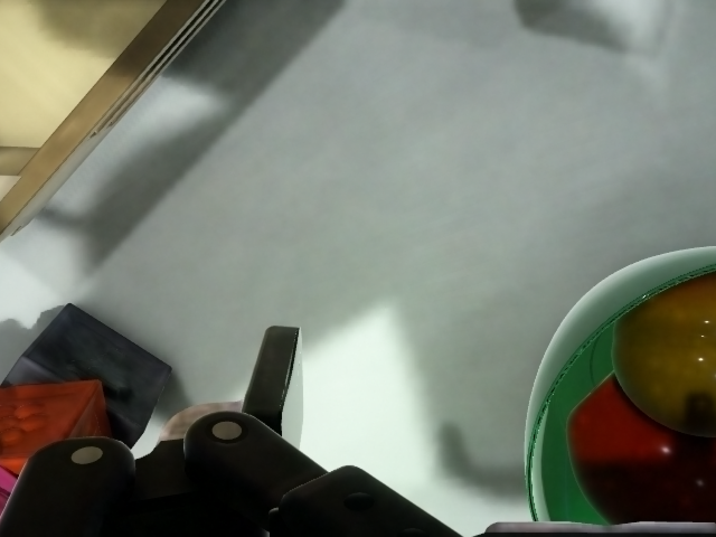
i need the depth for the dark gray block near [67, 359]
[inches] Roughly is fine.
About 12 inches
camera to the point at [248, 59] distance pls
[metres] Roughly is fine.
About 0.31 metres
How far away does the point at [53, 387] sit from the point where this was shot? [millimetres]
About 299 millimetres
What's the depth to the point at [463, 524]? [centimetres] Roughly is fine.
About 39 centimetres
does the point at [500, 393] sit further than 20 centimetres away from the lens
Yes
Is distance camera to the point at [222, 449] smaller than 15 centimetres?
Yes
